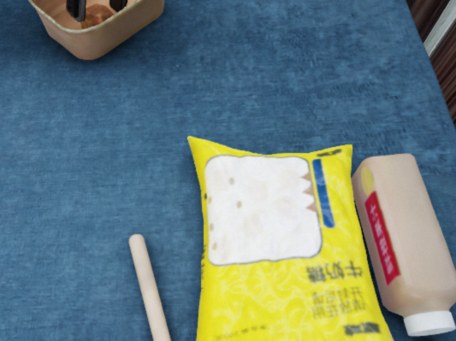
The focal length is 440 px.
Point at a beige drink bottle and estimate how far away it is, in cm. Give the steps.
Position in the image: (418, 238)
Opposite edges: (384, 155), (426, 311)
Apparent size = √((426 - 384)² + (311 - 155)²) = 162 px
True size ≈ 14.7 cm
Depth = focal length · true size / apparent size = 440 · 14.7 / 162 = 39.9 cm
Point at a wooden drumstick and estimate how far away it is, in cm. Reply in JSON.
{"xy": [161, 329], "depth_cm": 38.1}
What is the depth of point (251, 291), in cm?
37.8
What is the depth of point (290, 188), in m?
0.418
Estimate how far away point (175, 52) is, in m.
0.564
